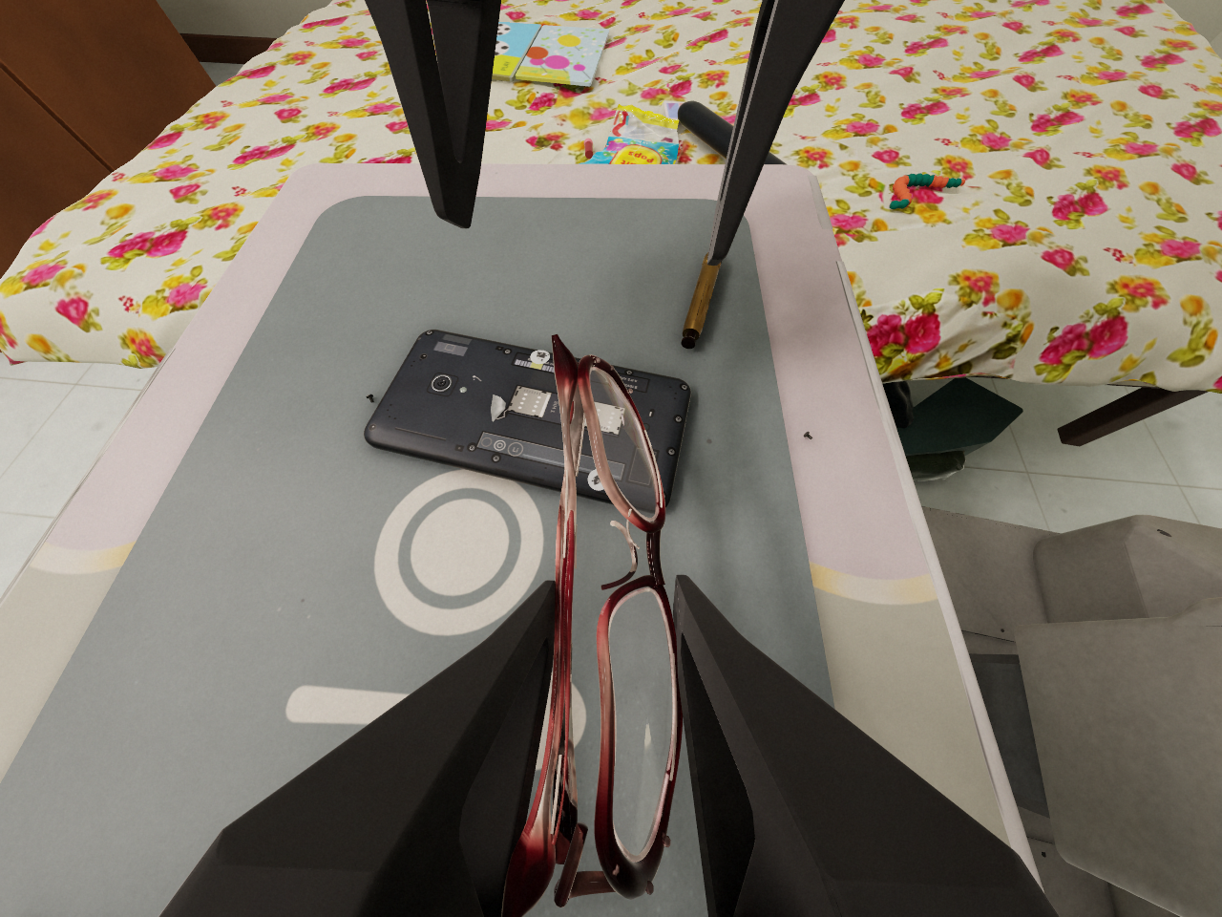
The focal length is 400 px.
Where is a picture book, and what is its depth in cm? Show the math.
Position in the image: (555, 45)
Edges: (529, 50), (600, 57)
Size in pixels = √((600 − 529)² + (57 − 50)²) = 71 px
True size ≈ 14.9 cm
Distance from the camera = focal length × true size / size in pixels = 400 × 14.9 / 71 = 83.9 cm
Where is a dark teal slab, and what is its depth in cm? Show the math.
Position in the image: (976, 422)
Edges: (935, 391), (976, 449)
Size in pixels = √((976 − 935)² + (449 − 391)²) = 71 px
True size ≈ 13.5 cm
Distance from the camera = focal length × true size / size in pixels = 400 × 13.5 / 71 = 76.1 cm
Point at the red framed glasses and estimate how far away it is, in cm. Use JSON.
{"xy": [628, 857], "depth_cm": 7.8}
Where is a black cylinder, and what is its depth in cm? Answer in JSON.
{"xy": [716, 126], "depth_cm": 59.9}
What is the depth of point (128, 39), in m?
1.055
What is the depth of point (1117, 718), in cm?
27.4
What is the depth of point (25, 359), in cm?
58.8
